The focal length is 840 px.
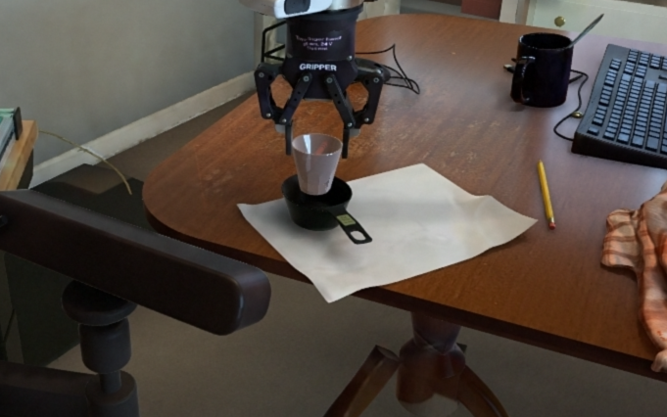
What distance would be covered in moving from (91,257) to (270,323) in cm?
174.3

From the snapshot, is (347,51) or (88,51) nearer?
(347,51)

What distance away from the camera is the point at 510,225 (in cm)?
98.5

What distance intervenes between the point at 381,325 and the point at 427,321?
0.72 meters

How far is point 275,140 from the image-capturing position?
3.931 feet

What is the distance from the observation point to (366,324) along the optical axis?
7.086 feet

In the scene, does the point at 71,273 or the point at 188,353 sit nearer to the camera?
the point at 71,273

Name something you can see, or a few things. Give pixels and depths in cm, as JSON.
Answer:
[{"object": "black keyboard", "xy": [624, 88], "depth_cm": 134.8}, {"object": "black mug", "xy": [545, 52], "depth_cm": 128.7}, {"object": "black measuring cup", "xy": [299, 210], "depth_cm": 96.3}, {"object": "small translucent cup", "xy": [320, 150], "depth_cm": 98.5}, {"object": "white sheet", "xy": [417, 204], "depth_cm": 104.7}]

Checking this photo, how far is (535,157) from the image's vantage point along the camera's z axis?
1180 millimetres

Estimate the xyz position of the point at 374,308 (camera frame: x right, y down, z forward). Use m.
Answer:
(0.107, 0.263, 2.222)

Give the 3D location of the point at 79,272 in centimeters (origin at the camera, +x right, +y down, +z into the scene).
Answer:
(-13.0, 3.3, 42.3)

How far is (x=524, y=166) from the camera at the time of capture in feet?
3.78

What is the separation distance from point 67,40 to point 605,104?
1889mm

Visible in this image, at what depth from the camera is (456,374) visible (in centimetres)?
150.3

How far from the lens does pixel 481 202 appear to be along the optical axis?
3.375 ft

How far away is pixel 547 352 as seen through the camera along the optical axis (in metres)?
2.10

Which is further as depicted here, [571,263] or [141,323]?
[141,323]

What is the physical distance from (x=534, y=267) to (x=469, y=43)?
0.76m
